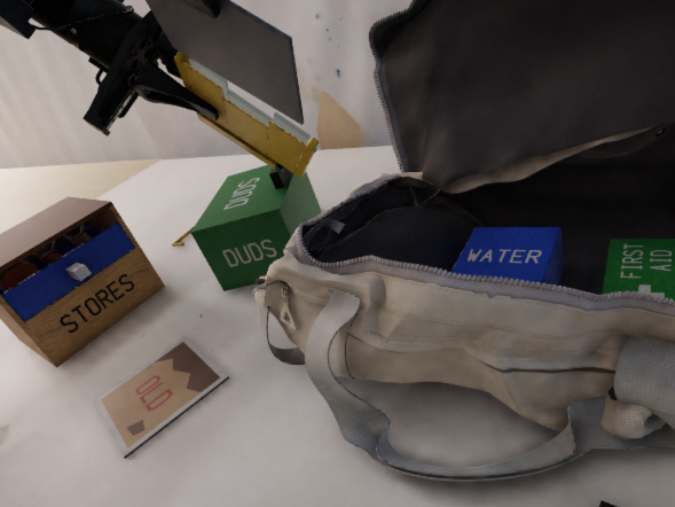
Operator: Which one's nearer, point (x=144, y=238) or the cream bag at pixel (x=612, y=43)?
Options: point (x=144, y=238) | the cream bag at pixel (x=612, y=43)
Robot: the cream bag at pixel (x=612, y=43)
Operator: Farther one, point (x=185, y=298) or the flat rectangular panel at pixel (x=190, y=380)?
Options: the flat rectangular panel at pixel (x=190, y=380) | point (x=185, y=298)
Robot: point (x=185, y=298)
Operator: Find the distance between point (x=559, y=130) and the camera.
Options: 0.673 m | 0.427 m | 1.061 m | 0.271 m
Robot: 0.427 m
